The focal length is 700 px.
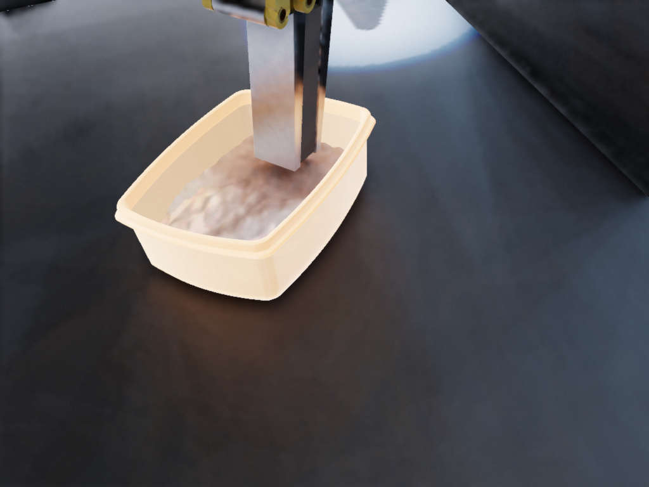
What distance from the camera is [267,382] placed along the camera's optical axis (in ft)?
0.826

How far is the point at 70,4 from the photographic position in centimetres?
55.8

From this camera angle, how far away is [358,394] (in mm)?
243

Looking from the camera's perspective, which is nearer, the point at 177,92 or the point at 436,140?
the point at 436,140

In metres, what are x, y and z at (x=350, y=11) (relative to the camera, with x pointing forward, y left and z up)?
(0.484, -0.018, 0.161)

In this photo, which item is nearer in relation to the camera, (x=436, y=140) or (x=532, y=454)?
(x=532, y=454)

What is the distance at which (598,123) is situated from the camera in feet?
1.077

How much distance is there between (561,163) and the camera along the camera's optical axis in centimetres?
32.6

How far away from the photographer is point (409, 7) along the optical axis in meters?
0.477

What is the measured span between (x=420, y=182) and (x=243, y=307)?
10.6cm

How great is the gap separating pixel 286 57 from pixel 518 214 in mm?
120

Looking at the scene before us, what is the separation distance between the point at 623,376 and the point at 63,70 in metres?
0.395

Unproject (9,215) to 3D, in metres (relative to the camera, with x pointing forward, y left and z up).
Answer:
(0.349, 0.158, 0.014)

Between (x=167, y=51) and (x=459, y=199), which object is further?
(x=167, y=51)

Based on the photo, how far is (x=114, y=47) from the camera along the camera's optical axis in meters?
0.486

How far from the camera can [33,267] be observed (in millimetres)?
316

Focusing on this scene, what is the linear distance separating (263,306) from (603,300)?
0.130 m
